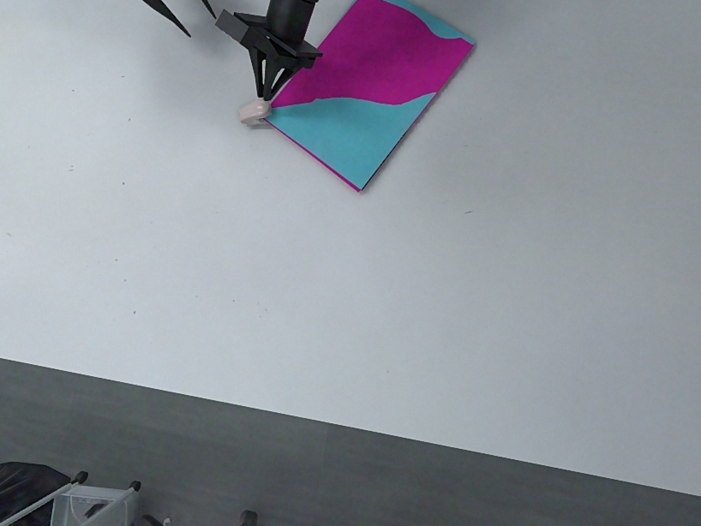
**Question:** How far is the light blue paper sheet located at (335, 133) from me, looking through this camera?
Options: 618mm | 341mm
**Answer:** 618mm

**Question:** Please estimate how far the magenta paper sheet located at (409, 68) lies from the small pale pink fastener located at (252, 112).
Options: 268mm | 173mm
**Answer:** 268mm

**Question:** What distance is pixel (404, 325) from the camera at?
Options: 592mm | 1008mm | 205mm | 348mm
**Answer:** 592mm

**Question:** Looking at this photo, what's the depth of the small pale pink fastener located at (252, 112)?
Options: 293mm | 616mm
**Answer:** 616mm

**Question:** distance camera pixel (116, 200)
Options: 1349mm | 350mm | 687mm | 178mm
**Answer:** 687mm

